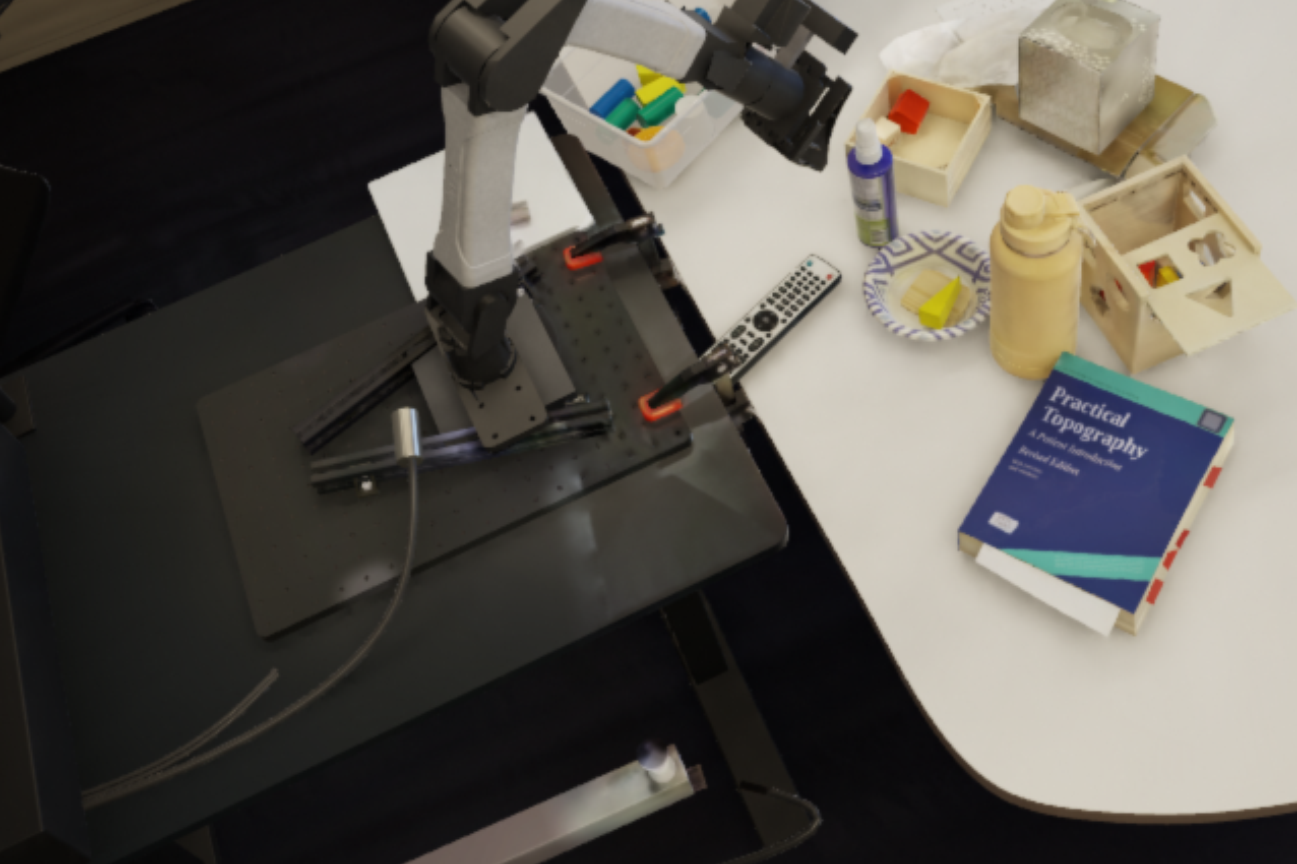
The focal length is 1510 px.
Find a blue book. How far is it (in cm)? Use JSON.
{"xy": [1072, 519], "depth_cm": 148.3}
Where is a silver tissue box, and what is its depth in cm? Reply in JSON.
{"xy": [1086, 102], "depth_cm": 168.3}
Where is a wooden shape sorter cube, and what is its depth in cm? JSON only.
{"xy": [1182, 318], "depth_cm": 149.9}
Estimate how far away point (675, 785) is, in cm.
88.5
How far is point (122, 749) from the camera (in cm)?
140.1
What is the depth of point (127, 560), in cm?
152.5
